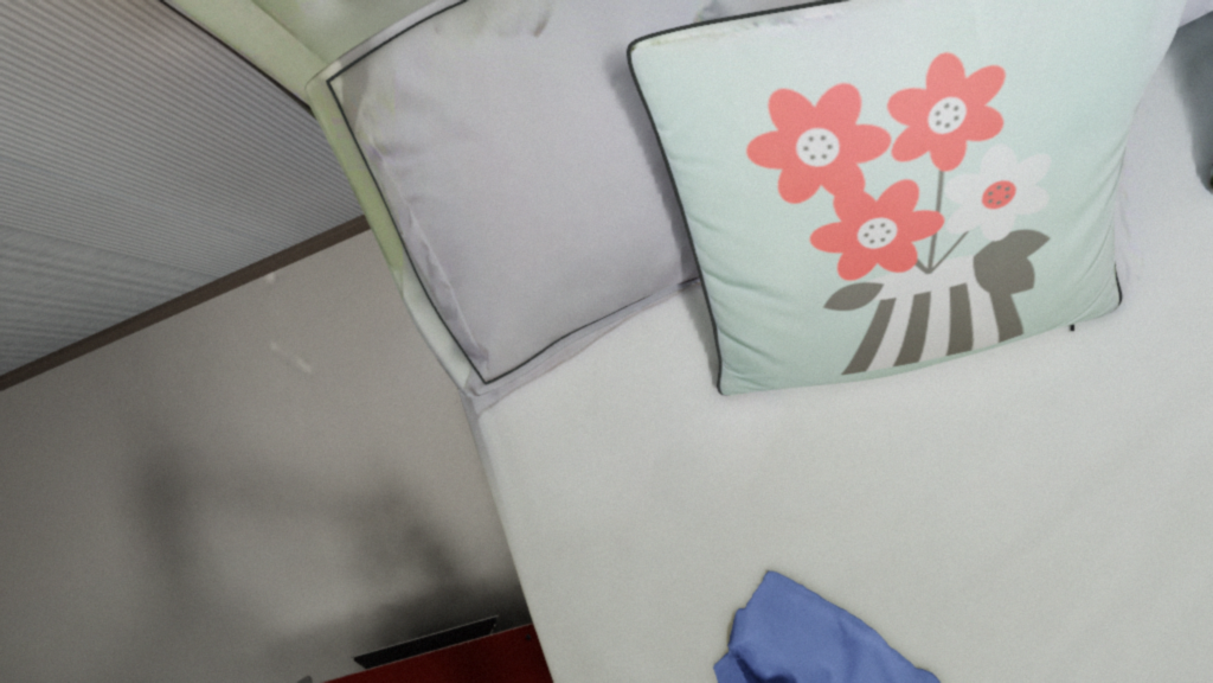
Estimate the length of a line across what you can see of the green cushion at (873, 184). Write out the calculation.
Actual size: about 38.2 cm
Edges: (682, 218), (1127, 141)
Apparent size = sqrt((1127 - 682)^2 + (218 - 141)^2) = 452 px
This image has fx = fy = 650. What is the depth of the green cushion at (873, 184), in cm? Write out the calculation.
Distance = focal length * actual size / apparent size = 650 * 38.2 / 452 = 54.9 cm
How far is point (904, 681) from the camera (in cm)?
69.6
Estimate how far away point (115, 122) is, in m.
0.93
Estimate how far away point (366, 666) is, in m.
1.26
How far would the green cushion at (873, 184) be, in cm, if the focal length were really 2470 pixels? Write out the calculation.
Distance = focal length * actual size / apparent size = 2470 * 38.2 / 452 = 208.7 cm
